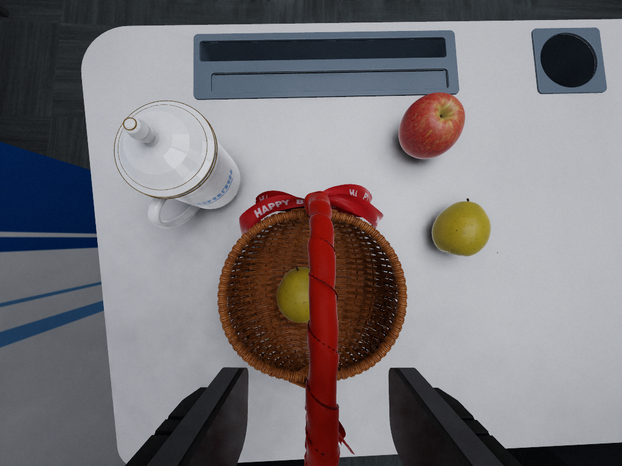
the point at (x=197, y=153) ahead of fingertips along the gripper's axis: 115 millimetres.
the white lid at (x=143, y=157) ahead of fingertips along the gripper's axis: 106 millimetres.
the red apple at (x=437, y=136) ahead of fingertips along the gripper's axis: 163 millimetres.
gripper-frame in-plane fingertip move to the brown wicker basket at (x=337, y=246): 32 millimetres right, 49 millimetres up.
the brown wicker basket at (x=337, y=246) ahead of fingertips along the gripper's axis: 207 millimetres.
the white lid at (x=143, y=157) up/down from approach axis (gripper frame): 122 millimetres up.
